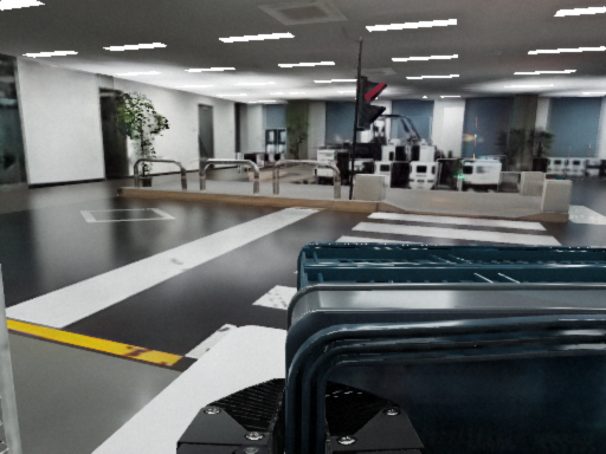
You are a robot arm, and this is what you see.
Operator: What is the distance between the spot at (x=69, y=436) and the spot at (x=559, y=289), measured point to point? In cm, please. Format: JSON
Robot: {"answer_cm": 177.7}
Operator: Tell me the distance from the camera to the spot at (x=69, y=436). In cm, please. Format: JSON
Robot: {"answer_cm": 150.2}
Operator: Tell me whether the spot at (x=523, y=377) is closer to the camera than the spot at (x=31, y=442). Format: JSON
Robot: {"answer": true}
